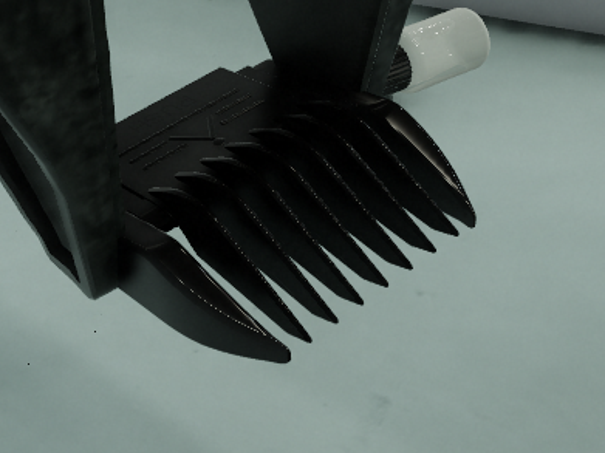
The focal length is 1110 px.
Distance between pixel 87,119 and the black guide comb @ 279,130 please
No need to be exact.
4 cm

Estimate how far pixel 6,173 lies from the small oil bottle @ 443,34 in the physical scene. No need to be exact.
22 cm

Could you estimate how far the black guide comb @ 279,130 is from the camera? No need to be exact.
16 cm

